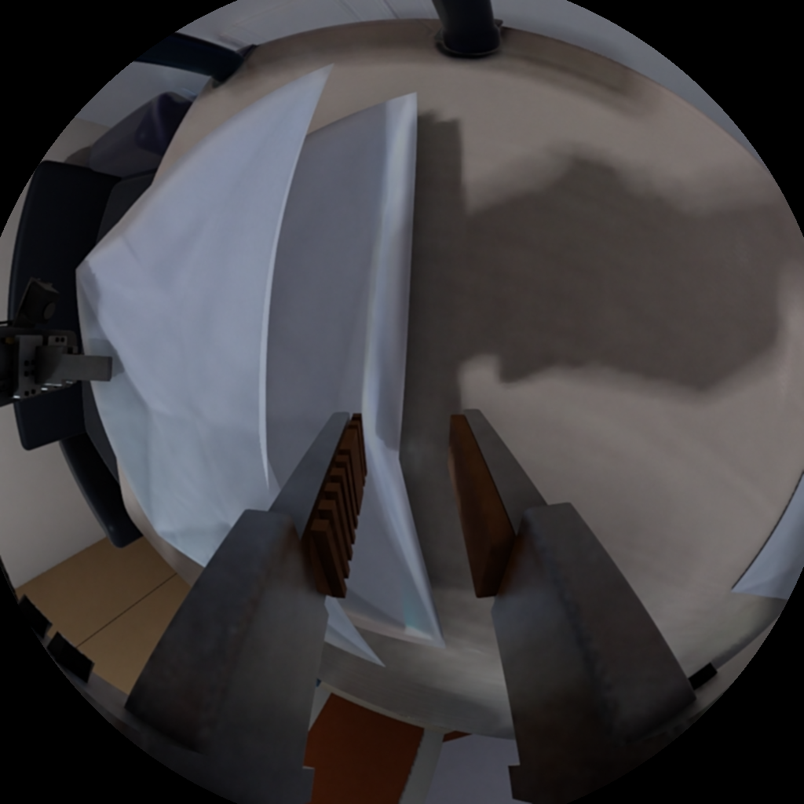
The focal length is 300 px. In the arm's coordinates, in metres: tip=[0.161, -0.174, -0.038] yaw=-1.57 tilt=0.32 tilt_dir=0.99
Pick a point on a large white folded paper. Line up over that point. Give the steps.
Large white folded paper: pixel (181, 462)
Where the gripper would land: (436, 405)
Gap right in the image ~ -0.138 m
Gap up in the image ~ -0.035 m
Image right, in the arm's axes = (cos(yaw), sin(yaw)) = (cos(-1.57), sin(-1.57)) = (0.001, -1.000)
Image up, in the arm's axes = (-sin(yaw), cos(yaw)) = (1.000, 0.001)
Move = gap right * image right + gap up * image up = -0.138 * (0.001, -1.000) + (-0.035) * (1.000, 0.001) = (-0.035, 0.138) m
Goal = tip + move = (0.161, -0.174) + (-0.035, 0.138) = (0.126, -0.036) m
Distance to move = sqrt((-0.035)**2 + 0.138**2) = 0.142 m
Lined up before moving (within 0.02 m)? 0.142 >= 0.02, so no
